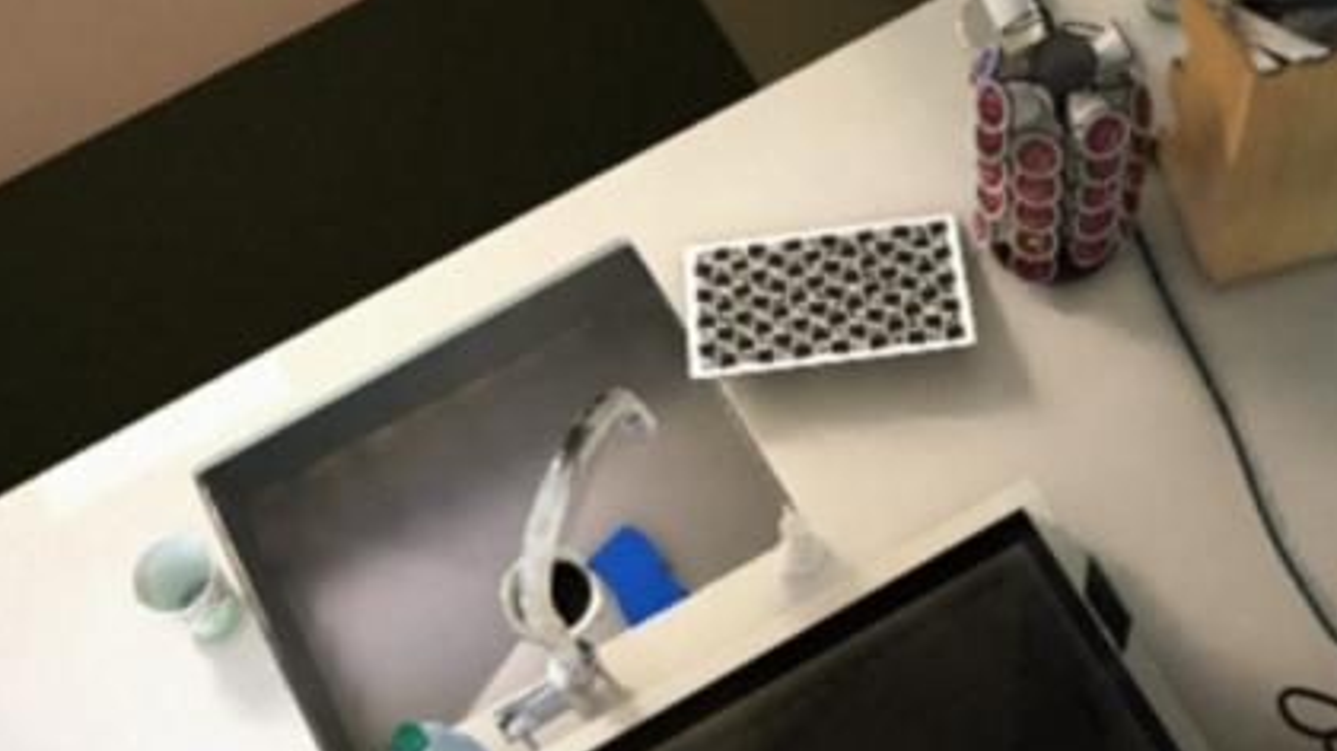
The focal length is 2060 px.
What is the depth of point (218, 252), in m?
3.38
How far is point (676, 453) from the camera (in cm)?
238.1
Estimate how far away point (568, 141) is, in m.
3.39
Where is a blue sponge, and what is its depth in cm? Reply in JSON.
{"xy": [619, 568], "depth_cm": 231.5}
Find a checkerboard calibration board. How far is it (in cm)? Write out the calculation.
Pixel: (762, 319)
Edge pixels: (688, 314), (963, 280)
Span in pixels = √((963 − 688)² + (314 − 280)²) = 277 px
Physical span ≈ 29.7 cm
Depth = focal length × physical span / span in pixels = 2060 × 29.7 / 277 = 220.9 cm
